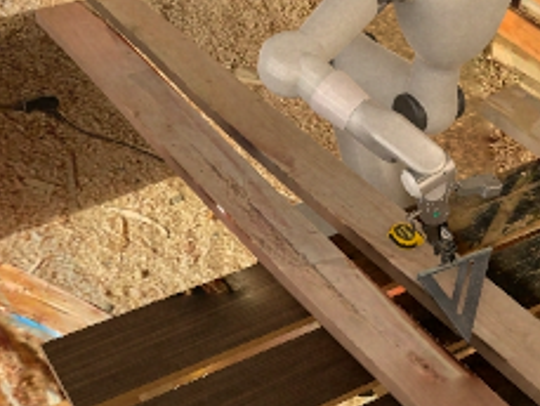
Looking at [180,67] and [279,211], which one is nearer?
[279,211]

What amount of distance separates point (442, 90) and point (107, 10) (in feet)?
3.042

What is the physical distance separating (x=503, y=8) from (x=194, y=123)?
29.31 inches

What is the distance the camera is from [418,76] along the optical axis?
226.1cm

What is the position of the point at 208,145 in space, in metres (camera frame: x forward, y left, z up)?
(2.235, 0.138, 0.131)

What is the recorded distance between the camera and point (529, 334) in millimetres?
1874

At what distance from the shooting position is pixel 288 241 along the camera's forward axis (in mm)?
2020

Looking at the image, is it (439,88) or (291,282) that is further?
(439,88)

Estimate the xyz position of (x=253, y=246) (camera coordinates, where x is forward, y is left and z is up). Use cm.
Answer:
(202.4, 3.3, -8.9)

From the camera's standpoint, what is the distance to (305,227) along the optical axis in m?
2.054

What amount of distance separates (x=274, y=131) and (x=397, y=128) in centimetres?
60.2

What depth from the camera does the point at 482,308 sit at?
1.917 meters

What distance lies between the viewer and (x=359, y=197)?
2.136m

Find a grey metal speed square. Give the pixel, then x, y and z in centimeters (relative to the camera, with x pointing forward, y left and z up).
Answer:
(477, 279), at (196.0, -41.5, -15.4)

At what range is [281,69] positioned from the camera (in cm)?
180.7

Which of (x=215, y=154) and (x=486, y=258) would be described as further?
(x=215, y=154)

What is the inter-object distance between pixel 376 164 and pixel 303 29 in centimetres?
76.9

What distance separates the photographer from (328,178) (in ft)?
7.141
